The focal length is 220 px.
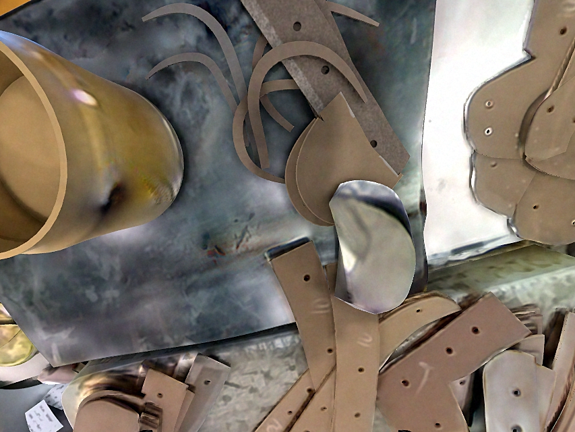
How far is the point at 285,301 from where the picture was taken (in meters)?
0.167

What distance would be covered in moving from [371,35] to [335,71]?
0.031 m

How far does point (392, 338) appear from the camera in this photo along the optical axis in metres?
0.171

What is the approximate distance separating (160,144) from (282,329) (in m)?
0.163

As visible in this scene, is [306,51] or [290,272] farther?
[290,272]

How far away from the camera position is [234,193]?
0.149 m

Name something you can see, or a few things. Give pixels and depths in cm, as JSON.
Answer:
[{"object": "curved trimmings", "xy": [253, 118], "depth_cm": 12.9}, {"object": "rounded grey plate", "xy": [389, 239], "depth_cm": 13.9}]

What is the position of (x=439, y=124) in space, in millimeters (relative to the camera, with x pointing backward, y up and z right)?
(-175, 71, 117)

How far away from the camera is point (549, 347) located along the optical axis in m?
0.187

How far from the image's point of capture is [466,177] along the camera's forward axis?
18.7 cm

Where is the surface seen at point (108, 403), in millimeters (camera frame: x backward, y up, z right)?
(-159, -144, -138)

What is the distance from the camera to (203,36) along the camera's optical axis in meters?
0.128

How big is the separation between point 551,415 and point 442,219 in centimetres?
16.4

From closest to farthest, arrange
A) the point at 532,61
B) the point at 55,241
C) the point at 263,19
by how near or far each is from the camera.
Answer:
1. the point at 55,241
2. the point at 263,19
3. the point at 532,61

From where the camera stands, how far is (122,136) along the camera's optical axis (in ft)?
0.283

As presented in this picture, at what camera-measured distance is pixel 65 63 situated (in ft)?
0.245

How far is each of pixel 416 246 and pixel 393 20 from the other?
14.2cm

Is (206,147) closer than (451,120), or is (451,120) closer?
(206,147)
